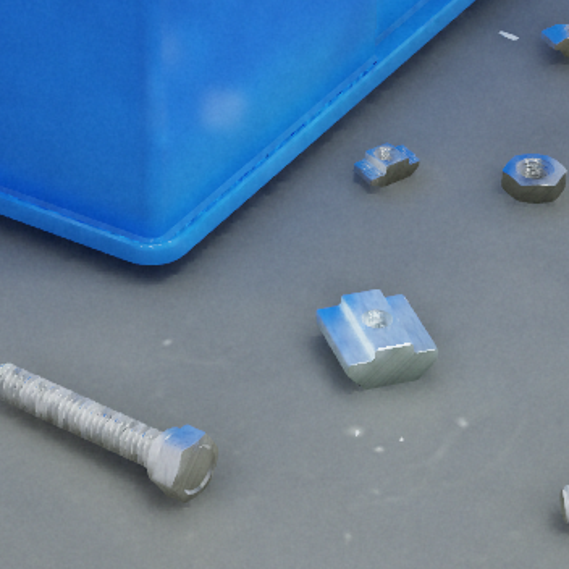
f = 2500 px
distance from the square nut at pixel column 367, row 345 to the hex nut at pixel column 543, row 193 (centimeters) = 7.6
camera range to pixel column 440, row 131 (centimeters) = 56.8
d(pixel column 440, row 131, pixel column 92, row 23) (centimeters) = 10.6
